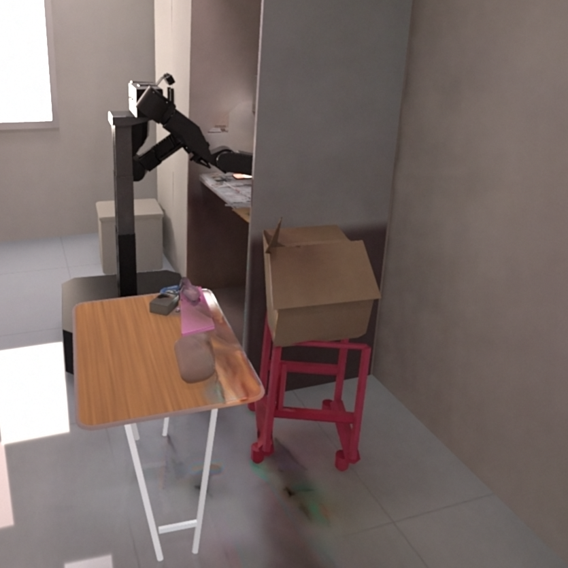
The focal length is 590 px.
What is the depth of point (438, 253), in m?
2.171
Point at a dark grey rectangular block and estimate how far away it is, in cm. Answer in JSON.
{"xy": [164, 306], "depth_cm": 203.7}
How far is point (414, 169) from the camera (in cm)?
226.1
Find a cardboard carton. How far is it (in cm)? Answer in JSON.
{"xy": [323, 274], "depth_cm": 194.2}
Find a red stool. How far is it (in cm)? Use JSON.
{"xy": [332, 415], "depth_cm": 203.9}
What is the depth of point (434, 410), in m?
2.272
